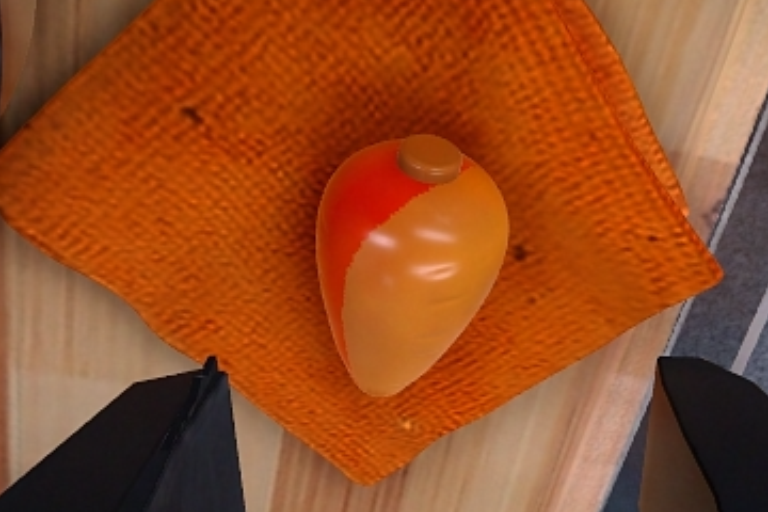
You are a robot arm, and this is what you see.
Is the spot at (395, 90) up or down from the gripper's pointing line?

Move up.

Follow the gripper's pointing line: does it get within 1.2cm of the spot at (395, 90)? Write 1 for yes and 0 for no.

0

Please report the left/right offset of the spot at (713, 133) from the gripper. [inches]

For the spot at (713, 133): 2in to the right.

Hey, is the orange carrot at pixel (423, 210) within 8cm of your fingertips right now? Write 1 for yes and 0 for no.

1

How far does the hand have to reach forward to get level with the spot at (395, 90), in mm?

It's 62mm.

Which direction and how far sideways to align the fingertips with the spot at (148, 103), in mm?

53mm to the left.

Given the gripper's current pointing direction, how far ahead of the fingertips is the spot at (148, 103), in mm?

61mm from the fingertips.

